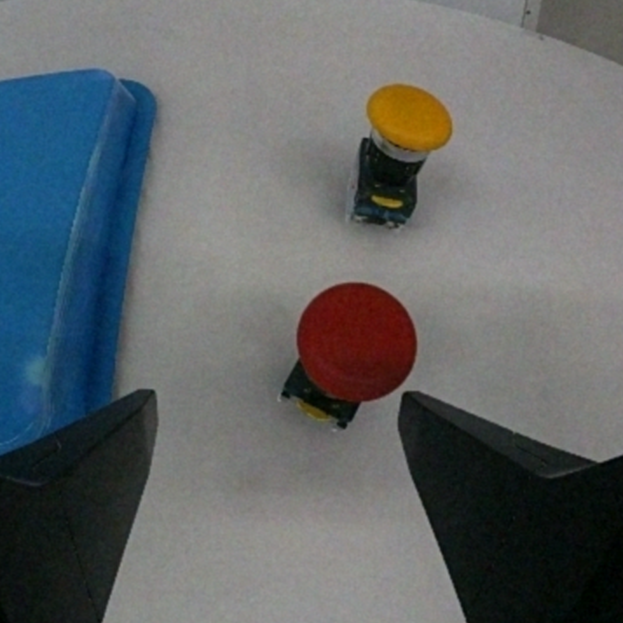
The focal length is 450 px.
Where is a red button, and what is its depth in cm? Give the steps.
Position in the image: (365, 346)
Opposite edges: (298, 327), (401, 383)
Span in the image = sqrt((401 - 298)^2 + (383 - 327)^2) = 117 px
True span ≈ 3.6 cm
Depth = focal length * true span / span in the image = 450 * 3.6 / 117 = 13.8 cm
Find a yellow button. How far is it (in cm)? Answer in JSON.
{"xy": [372, 199], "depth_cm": 20.8}
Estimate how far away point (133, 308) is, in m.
0.225
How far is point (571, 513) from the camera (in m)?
0.047
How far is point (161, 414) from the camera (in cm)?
20.5
